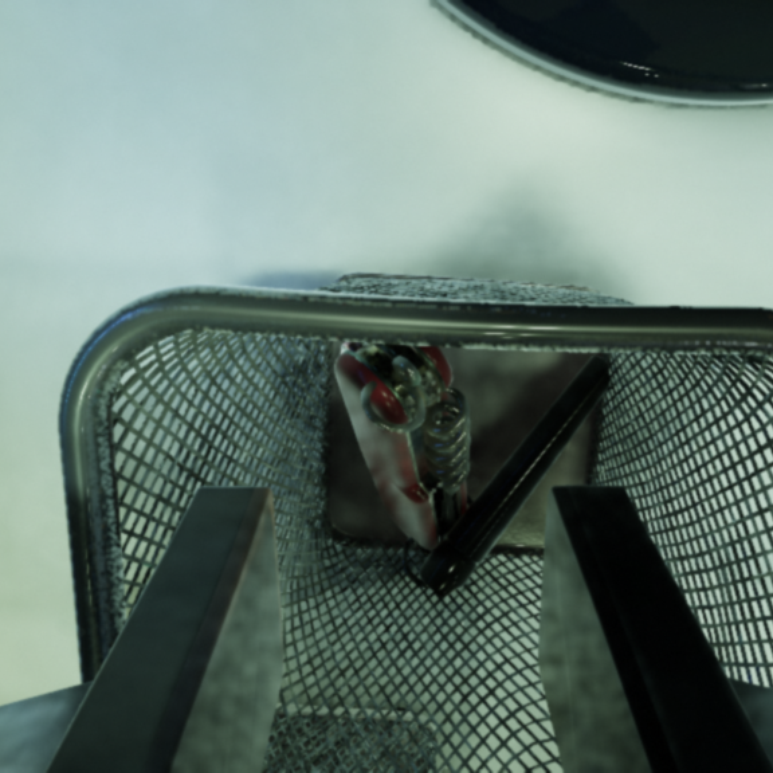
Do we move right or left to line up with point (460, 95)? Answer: right
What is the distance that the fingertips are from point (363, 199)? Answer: 13.3 centimetres
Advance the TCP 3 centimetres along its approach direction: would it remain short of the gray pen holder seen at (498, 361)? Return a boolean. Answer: false
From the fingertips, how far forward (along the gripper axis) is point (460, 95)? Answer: 13.1 centimetres
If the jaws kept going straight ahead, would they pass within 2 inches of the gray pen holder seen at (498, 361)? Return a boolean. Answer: true
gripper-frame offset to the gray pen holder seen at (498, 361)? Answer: 1.0 centimetres right; 1.6 centimetres up; 1.6 centimetres forward
